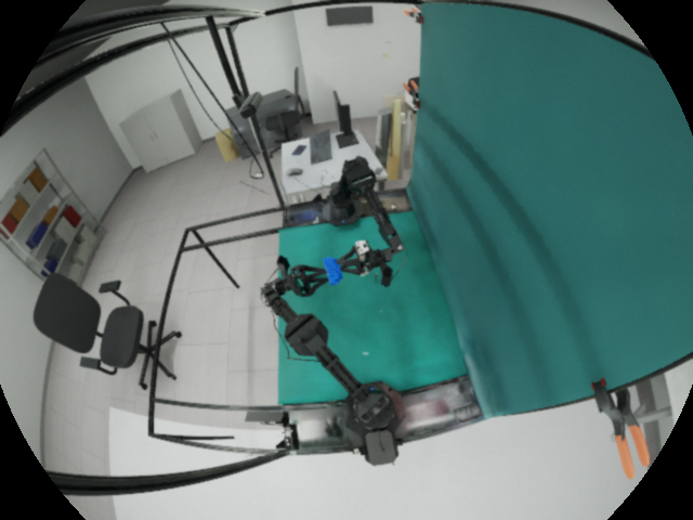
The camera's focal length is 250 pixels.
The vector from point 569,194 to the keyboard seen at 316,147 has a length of 173.7 cm.
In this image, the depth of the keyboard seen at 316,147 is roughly 177.7 cm.
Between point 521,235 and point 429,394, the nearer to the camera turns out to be point 521,235.
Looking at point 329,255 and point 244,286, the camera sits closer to point 329,255.
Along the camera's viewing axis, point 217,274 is 208.7 cm out.
